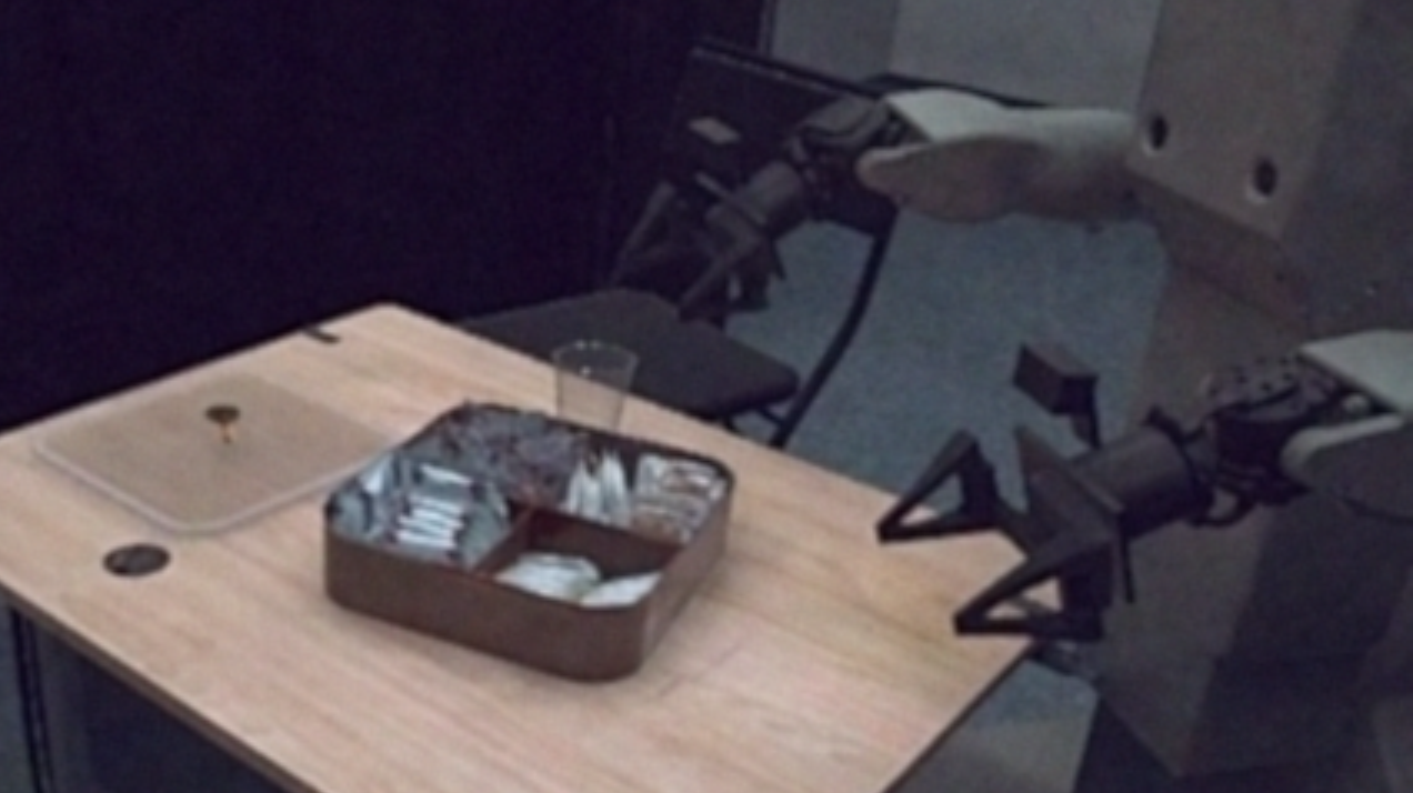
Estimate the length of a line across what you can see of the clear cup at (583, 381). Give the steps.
Actual span: about 6.1 cm
Endpoints: (556, 376), (626, 391)
Apparent span = sqrt((626 - 556)^2 + (391 - 376)^2) = 72 px
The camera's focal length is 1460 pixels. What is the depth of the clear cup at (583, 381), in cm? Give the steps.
Depth = focal length * actual span / apparent span = 1460 * 6.1 / 72 = 123.7 cm
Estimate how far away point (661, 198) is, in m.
1.256
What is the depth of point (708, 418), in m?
1.827
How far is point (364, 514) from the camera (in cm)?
106.7
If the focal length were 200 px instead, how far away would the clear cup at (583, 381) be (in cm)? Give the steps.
Depth = focal length * actual span / apparent span = 200 * 6.1 / 72 = 16.9 cm
